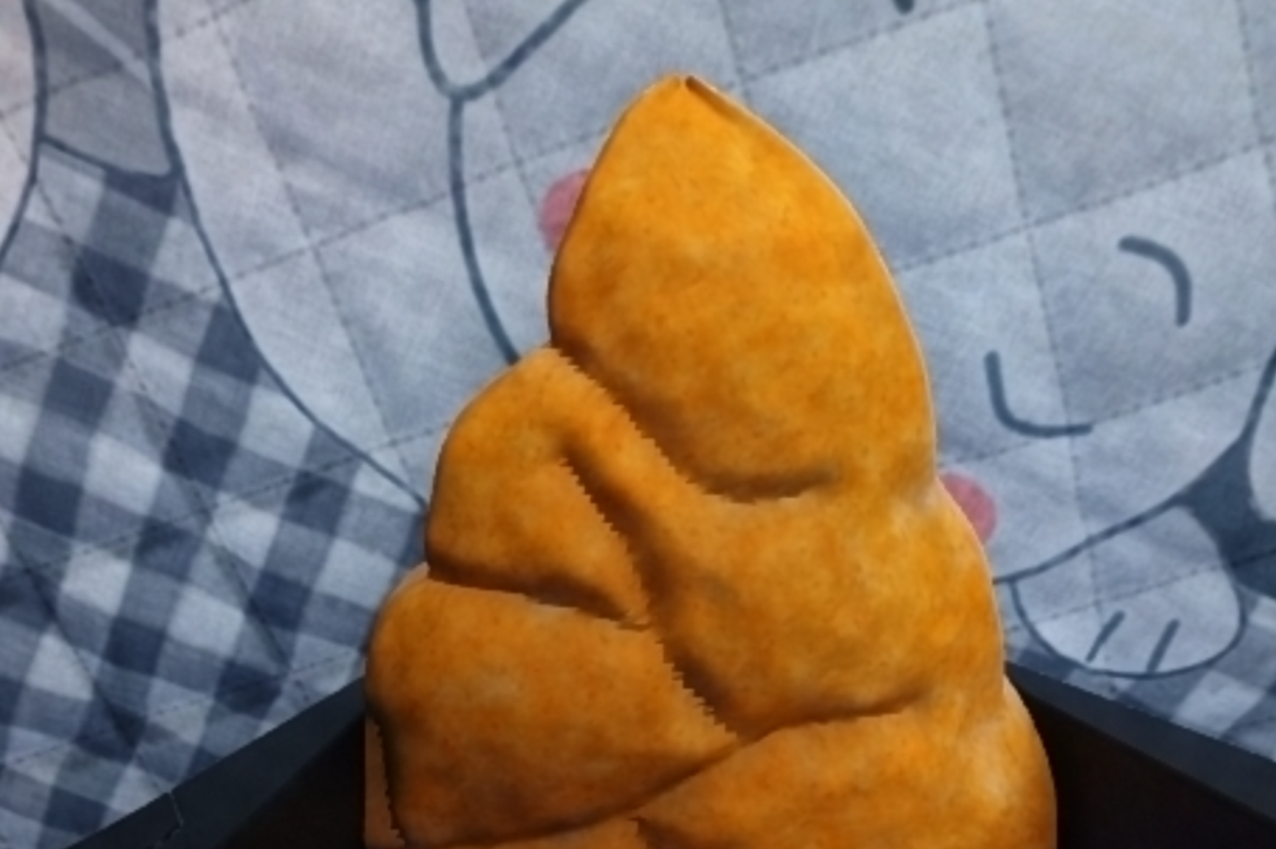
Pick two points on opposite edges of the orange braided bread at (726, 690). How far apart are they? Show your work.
Real span ≈ 6.8 cm
Endpoints: (363, 690), (1014, 690)
Span in the image = 1014 − 363 = 651 px
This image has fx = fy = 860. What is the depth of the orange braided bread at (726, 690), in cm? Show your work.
Depth = focal length × real span / span in the image = 860 × 6.8 / 651 = 9.0 cm
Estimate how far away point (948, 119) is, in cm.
12.4
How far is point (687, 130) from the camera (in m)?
0.076
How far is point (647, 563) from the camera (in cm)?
8.0
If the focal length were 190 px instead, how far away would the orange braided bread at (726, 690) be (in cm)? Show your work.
Depth = focal length × real span / span in the image = 190 × 6.8 / 651 = 2.0 cm
